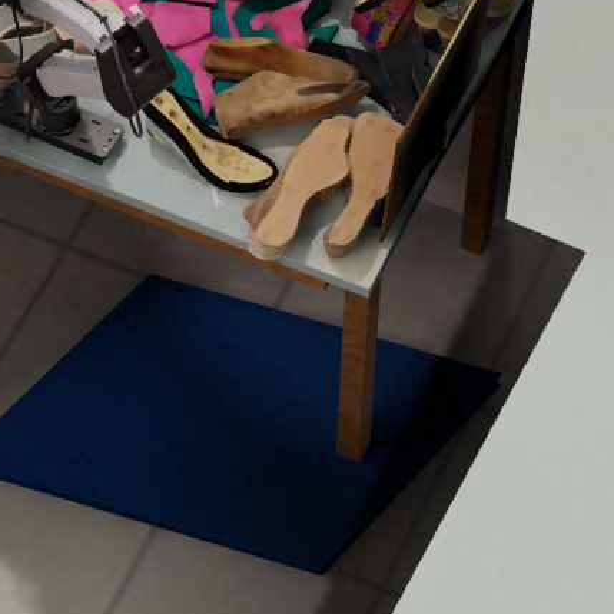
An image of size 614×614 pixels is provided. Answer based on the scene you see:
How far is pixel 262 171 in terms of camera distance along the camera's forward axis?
14.802 feet

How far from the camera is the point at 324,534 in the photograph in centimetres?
498.8

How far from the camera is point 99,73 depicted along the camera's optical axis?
4226 millimetres

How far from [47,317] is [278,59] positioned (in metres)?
0.911

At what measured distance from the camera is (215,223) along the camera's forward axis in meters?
4.479

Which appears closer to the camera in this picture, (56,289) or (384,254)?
(384,254)

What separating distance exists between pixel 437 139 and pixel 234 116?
12.45 inches

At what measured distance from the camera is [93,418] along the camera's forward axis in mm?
5105

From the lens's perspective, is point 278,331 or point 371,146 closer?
point 371,146

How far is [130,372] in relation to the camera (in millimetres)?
5158

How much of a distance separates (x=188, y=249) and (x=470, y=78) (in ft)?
3.024

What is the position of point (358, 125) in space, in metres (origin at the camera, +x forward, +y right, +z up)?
(4.513, 0.079, 0.280)

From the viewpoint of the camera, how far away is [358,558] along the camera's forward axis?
501.5 cm

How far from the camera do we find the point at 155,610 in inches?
195.09

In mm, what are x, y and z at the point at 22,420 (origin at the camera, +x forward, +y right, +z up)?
(5101, -497, -197)

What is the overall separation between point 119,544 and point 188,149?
2.769 feet
